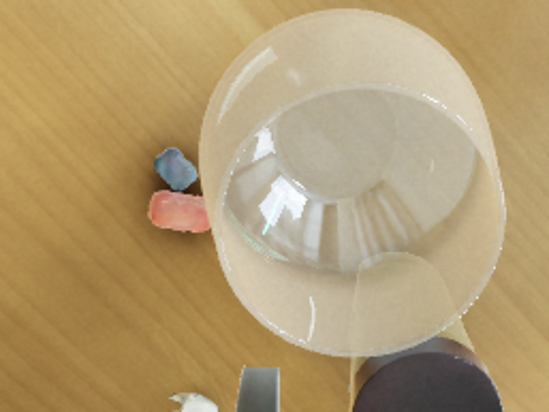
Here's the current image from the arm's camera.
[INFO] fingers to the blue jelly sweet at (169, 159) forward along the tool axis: 14 cm.
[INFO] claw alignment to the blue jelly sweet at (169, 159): Left: 8 cm and up: 3 cm.
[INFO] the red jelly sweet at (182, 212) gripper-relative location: Left: 7 cm, up: 1 cm and forward: 13 cm.
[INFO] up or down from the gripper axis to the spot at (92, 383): Down.
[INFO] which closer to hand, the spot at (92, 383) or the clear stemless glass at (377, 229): The clear stemless glass.
